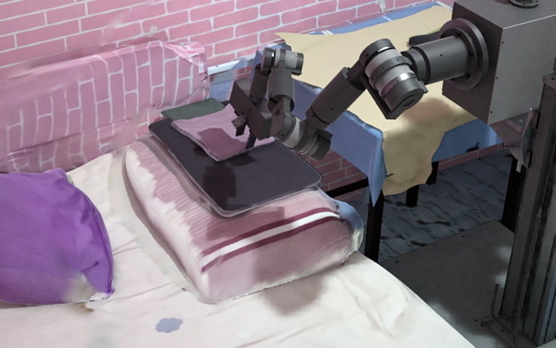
> How far into the scene is the spot at (258, 189), counting from the camera?
2.76 m
> Tell me the distance from the camera to the dark rectangular slab at (257, 184).
2.78 m
> Checking: how far is the spot at (463, 111) from my camera right now?
2.83 m
> Range to the dark grey-green cloth at (211, 102)?
3.14 m
> camera to the spot at (254, 209) distance pls
2.71 m
> distance from camera to the spot at (528, 26)?
2.36 m
> What's the distance to the spot at (306, 253) from the camera position?
2.64 m
